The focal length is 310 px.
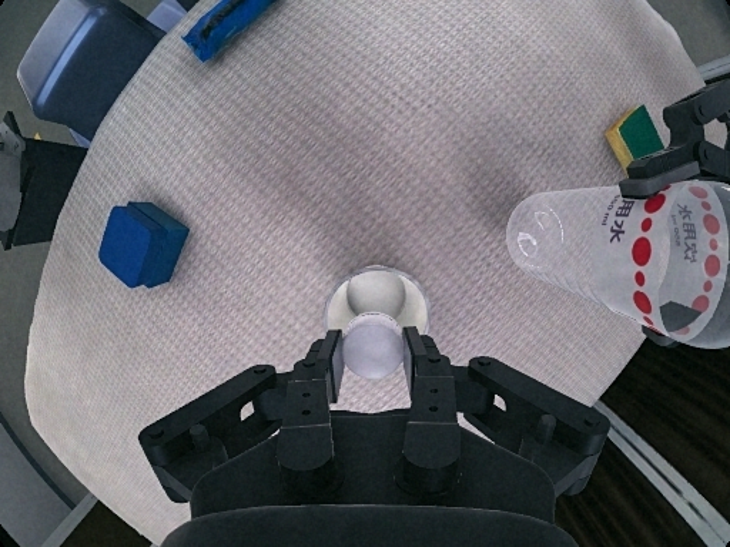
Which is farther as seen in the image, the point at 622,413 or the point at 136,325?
the point at 622,413

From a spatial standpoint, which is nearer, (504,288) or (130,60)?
(504,288)

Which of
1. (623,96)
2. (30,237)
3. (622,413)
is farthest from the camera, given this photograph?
(622,413)

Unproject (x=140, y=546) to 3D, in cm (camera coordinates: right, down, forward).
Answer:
(-84.6, 102.8, 62.2)

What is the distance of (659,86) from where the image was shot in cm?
22.7

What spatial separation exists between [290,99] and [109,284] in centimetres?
29.9

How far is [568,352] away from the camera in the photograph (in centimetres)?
28.7

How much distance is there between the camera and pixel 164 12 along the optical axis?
52.6cm

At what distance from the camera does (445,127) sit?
0.25 metres

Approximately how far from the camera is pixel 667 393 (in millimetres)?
366

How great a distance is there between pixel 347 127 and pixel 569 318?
0.29m

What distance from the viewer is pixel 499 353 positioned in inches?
11.36

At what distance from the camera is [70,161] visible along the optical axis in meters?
0.37

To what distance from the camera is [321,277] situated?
279 millimetres

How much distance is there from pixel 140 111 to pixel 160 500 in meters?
0.59

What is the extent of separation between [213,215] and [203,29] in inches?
7.65

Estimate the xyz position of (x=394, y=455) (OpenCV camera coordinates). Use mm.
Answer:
(7, 43, 65)
